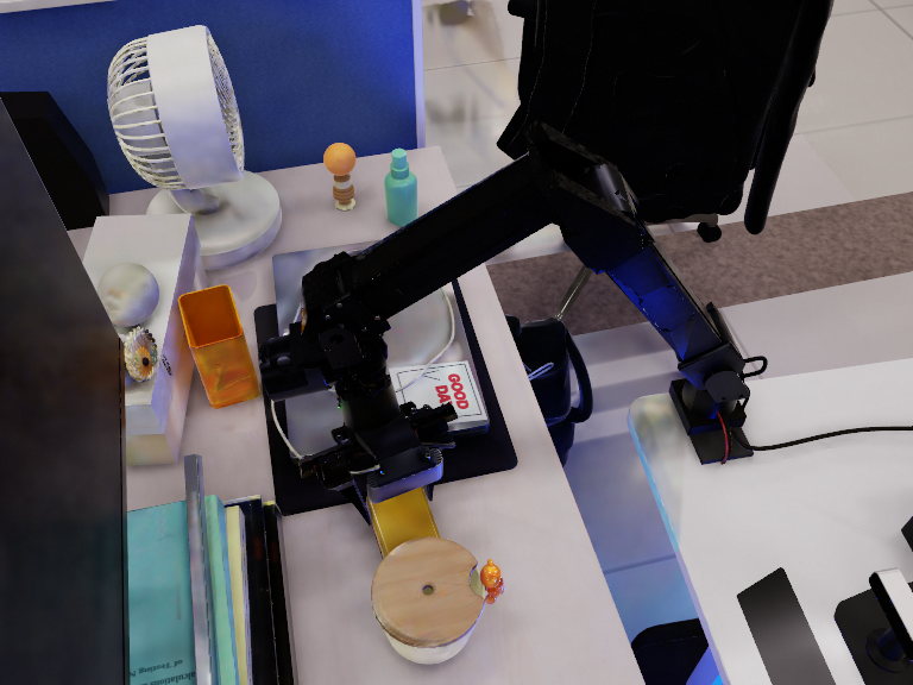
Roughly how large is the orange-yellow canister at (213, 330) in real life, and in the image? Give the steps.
Actual span ≈ 14.0 cm
Edge pixels: (202, 290), (235, 404)
Apparent span = √((235 - 202)² + (404 - 290)²) = 119 px
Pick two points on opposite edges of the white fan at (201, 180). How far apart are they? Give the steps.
Actual span ≈ 30.2 cm
Edge pixels: (144, 38), (236, 265)
Apparent span = √((236 - 144)² + (265 - 38)²) = 245 px
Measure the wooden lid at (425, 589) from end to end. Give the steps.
Actual span ≈ 10.5 cm
Edge pixels: (416, 538), (436, 647)
Apparent span = √((436 - 416)² + (647 - 538)²) = 111 px
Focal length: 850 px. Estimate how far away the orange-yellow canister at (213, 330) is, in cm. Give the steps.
Depth = focal length × actual span / apparent span = 850 × 14.0 / 119 = 100.0 cm
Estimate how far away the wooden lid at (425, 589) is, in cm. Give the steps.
Depth = focal length × actual span / apparent span = 850 × 10.5 / 111 = 80.4 cm
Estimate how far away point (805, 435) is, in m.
0.990
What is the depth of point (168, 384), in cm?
93.2
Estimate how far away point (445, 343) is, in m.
1.048
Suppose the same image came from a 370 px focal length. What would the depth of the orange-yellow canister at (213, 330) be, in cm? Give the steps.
Depth = focal length × actual span / apparent span = 370 × 14.0 / 119 = 43.5 cm
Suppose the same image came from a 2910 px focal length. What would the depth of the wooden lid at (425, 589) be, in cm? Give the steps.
Depth = focal length × actual span / apparent span = 2910 × 10.5 / 111 = 275.3 cm
